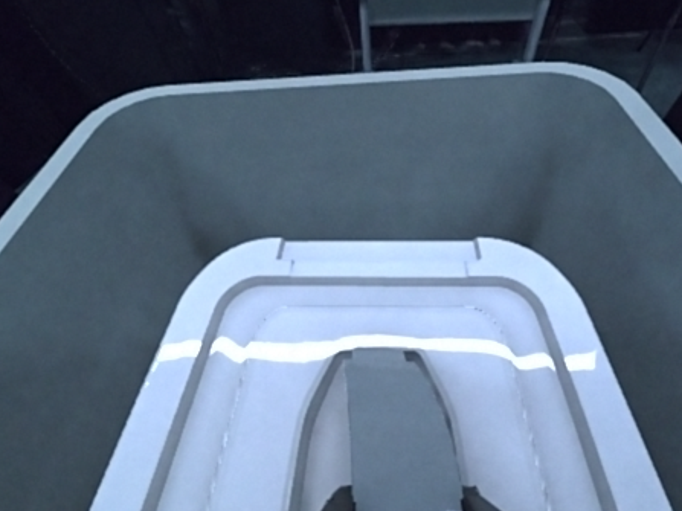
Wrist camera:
Find the depth of the spot at (597, 151). (Unit: inches) No need to be exact.
=> 6 inches
Report the depth value at the spot at (211, 179). (Unit: inches) No need to be exact.
=> 9 inches
quick q: the spot at (3, 191) under 120 inches from the cam? (yes/no)
=> yes
What's the distance to the spot at (31, 160) from the camera position in inches? No need to be exact.
=> 61 inches
The spot at (84, 125) — depth in inches? No need to be exact.
=> 8 inches
